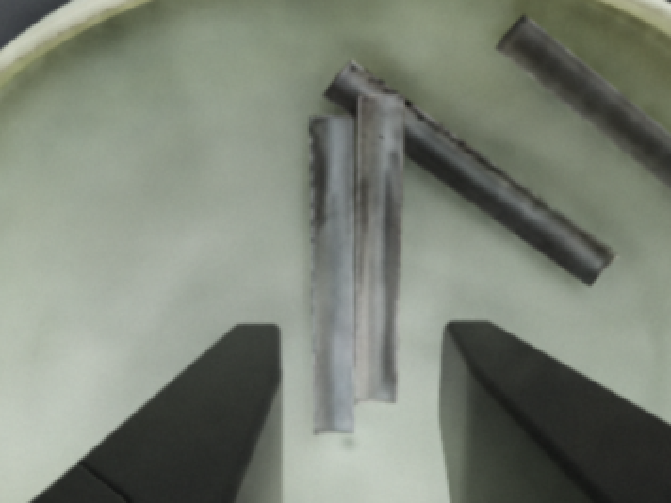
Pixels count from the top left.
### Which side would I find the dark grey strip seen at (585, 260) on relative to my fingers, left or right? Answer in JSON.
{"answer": "right"}

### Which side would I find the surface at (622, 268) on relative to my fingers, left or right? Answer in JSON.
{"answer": "right"}

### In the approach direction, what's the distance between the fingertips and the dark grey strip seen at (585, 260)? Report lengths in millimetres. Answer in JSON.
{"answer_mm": 9}

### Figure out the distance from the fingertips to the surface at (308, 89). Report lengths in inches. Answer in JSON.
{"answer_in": 1.1}

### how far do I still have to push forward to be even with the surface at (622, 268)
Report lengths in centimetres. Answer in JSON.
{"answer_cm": 1.0}

